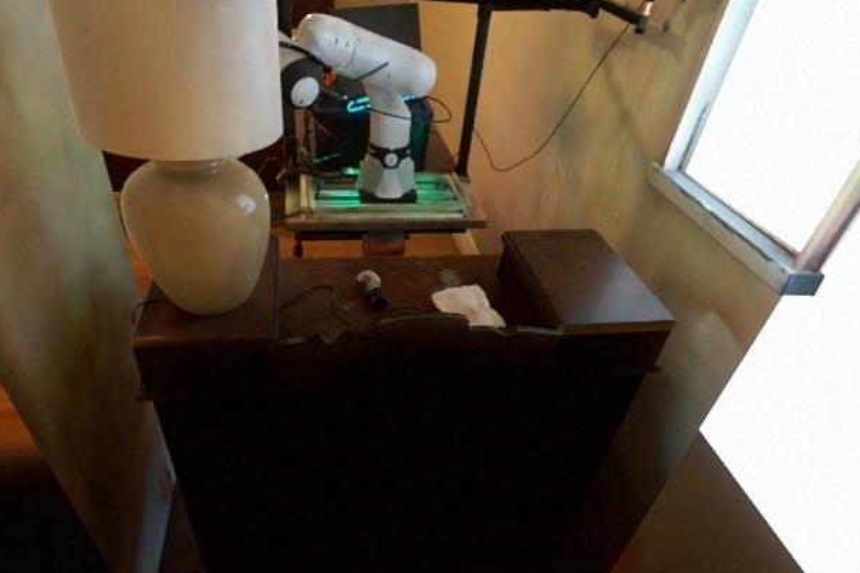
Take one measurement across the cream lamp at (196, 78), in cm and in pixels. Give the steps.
Actual size ≈ 28.0 cm
Edge pixels: (71, 108), (278, 60)
Apparent size = √((278 - 71)² + (108 - 60)²) = 212 px
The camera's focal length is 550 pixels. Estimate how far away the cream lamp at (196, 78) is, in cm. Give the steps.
Distance = focal length · actual size / apparent size = 550 · 28.0 / 212 = 72.6 cm
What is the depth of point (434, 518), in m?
1.40
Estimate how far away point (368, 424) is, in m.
1.13
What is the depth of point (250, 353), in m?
0.96
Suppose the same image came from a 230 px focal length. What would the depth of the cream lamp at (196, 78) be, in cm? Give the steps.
Distance = focal length · actual size / apparent size = 230 · 28.0 / 212 = 30.4 cm
